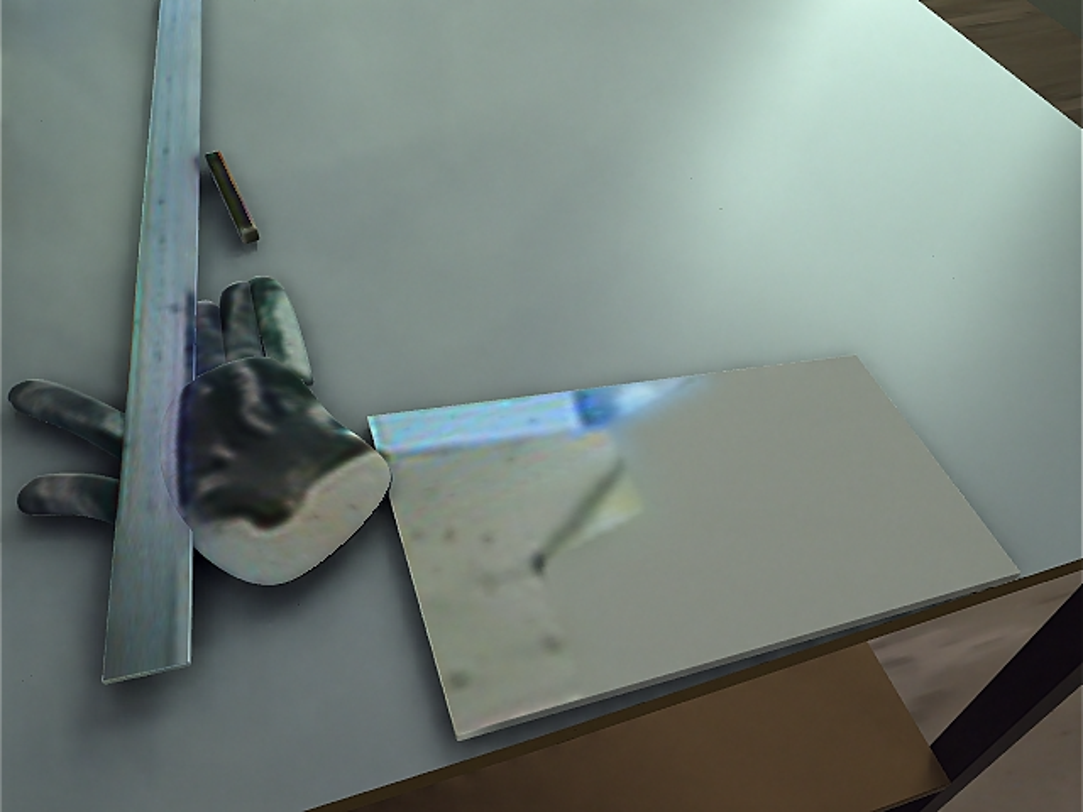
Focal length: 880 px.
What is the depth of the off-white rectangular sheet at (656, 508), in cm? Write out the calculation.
Actual size ≈ 25.6 cm
Edges: (411, 579), (916, 435)
Size in pixels = sqrt((916 - 411)^2 + (579 - 435)^2) = 525 px
Depth = focal length * actual size / size in pixels = 880 * 25.6 / 525 = 42.9 cm
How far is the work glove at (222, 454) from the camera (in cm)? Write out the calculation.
Actual size ≈ 8.2 cm
Edges: (166, 488), (317, 399)
Size in pixels = sqrt((317 - 166)^2 + (488 - 399)^2) = 175 px
Depth = focal length * actual size / size in pixels = 880 * 8.2 / 175 = 41.2 cm
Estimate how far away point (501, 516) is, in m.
0.408
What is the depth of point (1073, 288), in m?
0.521
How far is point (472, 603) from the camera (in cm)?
37.9
